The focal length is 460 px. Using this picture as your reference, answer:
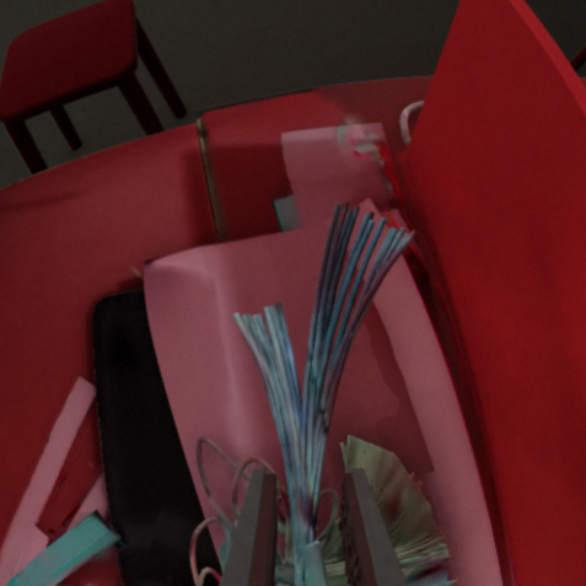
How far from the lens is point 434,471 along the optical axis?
0.204 m

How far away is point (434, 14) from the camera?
139.5 cm

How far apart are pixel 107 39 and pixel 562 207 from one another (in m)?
0.875

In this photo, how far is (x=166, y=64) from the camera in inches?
51.26

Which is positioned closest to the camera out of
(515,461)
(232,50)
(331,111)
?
(515,461)

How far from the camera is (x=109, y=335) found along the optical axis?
0.224 meters

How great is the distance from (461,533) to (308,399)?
13.6 centimetres

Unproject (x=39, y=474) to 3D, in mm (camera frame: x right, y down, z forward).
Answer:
(-138, 94, 207)

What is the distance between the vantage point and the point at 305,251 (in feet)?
0.789

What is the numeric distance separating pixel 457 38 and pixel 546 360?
0.132m

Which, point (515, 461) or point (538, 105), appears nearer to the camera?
point (538, 105)

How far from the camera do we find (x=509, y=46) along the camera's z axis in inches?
5.11

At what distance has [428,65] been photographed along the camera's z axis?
4.241 ft

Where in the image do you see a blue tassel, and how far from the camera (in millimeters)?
(301, 453), 114 millimeters

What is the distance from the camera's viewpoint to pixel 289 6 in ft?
4.578

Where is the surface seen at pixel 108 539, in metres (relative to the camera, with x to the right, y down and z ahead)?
(-0.091, 0.118, 0.187)

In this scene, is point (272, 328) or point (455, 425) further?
point (455, 425)

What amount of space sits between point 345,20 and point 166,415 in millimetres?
1542
